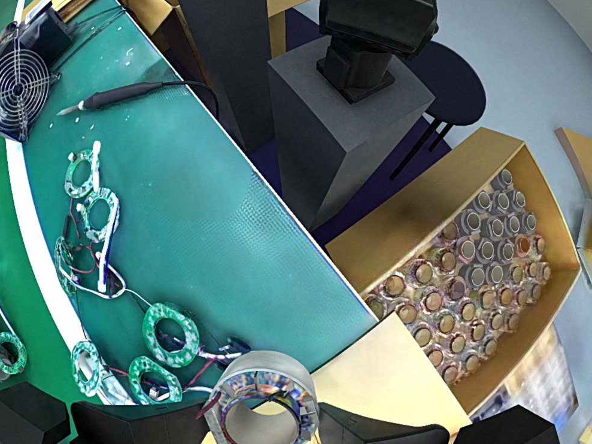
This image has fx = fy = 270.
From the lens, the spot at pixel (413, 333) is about 43.5 centimetres away.
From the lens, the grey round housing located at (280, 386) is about 11.1 centimetres away.
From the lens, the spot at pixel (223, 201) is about 23.1 centimetres away.
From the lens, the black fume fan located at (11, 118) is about 20.5 centimetres away.
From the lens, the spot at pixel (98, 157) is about 23.5 centimetres away.
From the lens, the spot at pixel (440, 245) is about 48.0 centimetres away.
